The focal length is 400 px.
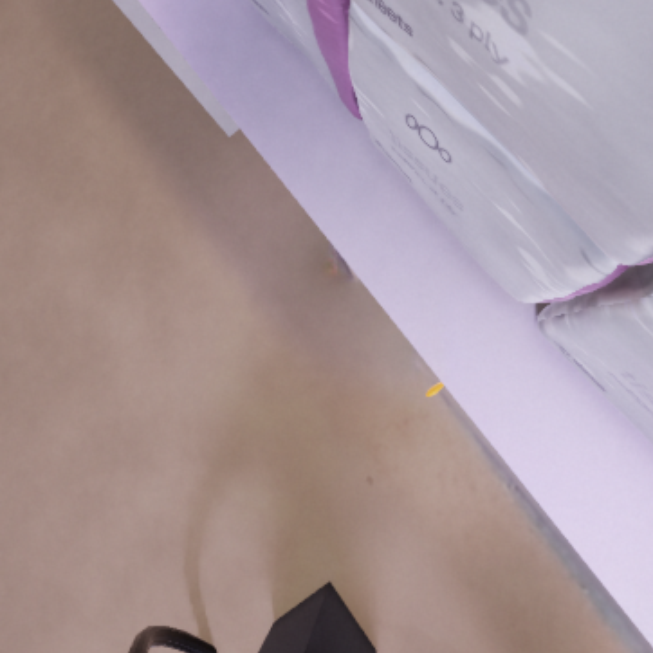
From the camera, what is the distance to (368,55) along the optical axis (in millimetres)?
107

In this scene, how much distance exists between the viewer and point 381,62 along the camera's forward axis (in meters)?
0.104

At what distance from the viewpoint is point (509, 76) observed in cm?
6.3

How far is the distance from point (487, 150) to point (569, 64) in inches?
1.64

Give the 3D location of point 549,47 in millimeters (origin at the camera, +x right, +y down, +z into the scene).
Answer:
(31, -39, 53)

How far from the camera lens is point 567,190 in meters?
0.074

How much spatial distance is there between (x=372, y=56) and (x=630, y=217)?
0.261 ft

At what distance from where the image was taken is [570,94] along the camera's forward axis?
55 millimetres

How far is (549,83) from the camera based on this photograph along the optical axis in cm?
5.7

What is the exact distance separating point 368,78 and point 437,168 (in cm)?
3.4

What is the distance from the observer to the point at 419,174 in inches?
5.40

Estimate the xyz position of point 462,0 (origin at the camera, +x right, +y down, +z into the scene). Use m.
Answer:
(0.022, -0.052, 0.060)

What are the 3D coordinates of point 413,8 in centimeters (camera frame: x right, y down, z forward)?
(1.7, -6.2, 7.3)

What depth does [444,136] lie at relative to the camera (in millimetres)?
104

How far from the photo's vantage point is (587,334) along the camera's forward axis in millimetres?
115
